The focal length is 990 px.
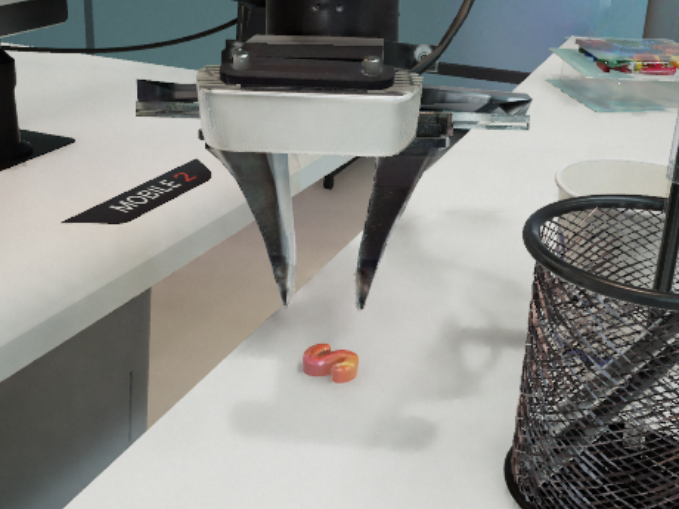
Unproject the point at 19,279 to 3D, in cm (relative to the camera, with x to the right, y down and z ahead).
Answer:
(-16.2, 1.3, 50.2)

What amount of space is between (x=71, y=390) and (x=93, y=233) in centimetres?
30.2

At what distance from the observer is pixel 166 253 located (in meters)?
0.60

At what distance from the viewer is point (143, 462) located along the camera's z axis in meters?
0.36

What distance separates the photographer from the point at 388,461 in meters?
0.37

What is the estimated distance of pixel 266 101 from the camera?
0.33m

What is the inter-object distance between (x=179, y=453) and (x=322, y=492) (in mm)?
57

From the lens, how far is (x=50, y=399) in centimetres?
79.8

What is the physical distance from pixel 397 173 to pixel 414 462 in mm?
117

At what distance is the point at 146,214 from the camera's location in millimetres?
598

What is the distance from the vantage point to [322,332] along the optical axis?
0.46 m

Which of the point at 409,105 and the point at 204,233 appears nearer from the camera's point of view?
the point at 409,105

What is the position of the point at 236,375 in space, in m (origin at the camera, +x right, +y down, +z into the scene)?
(-0.044, 0.052, 0.423)

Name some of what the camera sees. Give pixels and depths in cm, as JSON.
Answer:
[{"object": "black mesh pen container", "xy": [598, 502], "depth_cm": 31.7}, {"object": "orange letter", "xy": [322, 354], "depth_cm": 43.3}]

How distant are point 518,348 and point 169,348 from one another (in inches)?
63.05

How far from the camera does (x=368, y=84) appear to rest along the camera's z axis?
328 millimetres

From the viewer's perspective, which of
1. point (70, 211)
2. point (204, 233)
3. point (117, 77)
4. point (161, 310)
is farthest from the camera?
point (161, 310)

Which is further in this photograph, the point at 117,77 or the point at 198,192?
the point at 117,77
